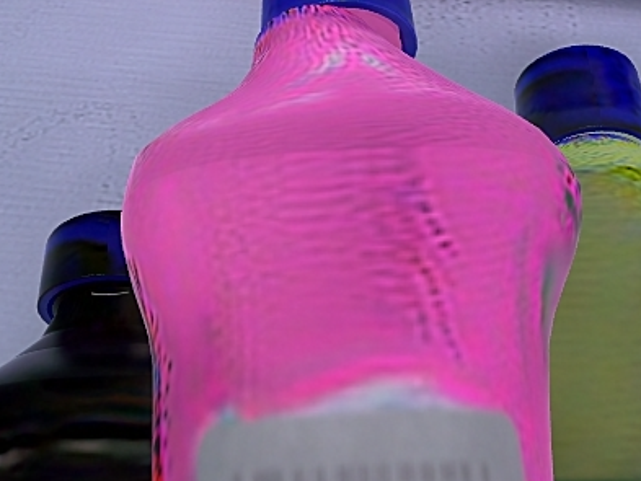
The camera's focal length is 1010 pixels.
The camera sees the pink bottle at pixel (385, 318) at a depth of 6 inches.
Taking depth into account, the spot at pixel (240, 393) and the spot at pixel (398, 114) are 2 inches apart.
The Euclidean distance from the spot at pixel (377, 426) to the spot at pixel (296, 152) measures 2 inches.
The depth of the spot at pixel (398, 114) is 7 inches.
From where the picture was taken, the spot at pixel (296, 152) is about 6 inches away.
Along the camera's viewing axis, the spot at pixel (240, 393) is 6 inches out.
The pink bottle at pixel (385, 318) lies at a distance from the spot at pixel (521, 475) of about 1 inch.
